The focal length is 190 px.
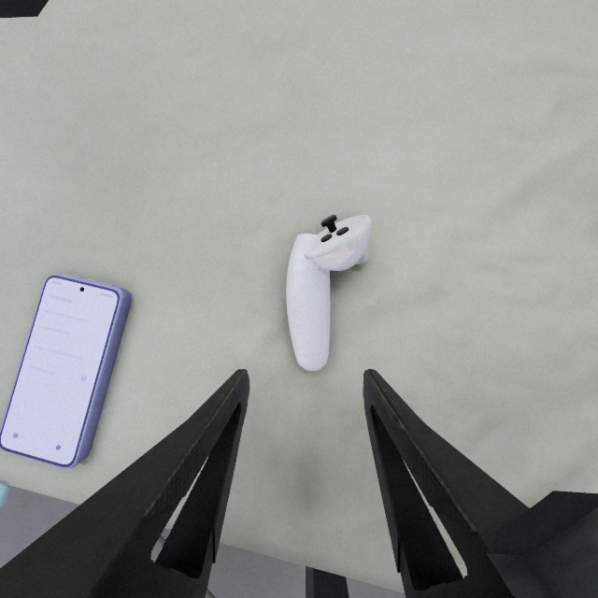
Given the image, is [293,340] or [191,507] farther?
[293,340]

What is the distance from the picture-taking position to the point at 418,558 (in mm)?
61

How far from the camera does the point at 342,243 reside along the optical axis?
0.12 m

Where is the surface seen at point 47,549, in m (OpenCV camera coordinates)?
(-0.045, 0.044, 0.034)

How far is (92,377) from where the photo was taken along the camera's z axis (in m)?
0.17

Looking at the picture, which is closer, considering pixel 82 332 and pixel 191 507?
pixel 191 507

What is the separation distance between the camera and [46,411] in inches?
6.55

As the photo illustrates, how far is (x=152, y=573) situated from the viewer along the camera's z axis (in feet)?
0.14

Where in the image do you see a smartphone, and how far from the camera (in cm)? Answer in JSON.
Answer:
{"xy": [62, 413], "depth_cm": 16.6}

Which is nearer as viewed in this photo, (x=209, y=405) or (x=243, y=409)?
(x=209, y=405)

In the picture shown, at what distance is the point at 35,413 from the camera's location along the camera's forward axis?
16.7 centimetres

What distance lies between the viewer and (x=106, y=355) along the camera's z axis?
6.60 inches

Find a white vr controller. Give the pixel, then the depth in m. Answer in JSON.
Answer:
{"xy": [307, 287], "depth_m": 0.139}

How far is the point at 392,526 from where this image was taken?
67 mm

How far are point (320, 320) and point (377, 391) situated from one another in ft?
0.23

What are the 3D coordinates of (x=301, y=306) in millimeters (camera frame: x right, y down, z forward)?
(2, 5, 141)

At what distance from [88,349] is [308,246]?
0.21 m

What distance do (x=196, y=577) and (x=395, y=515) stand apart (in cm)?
6.6
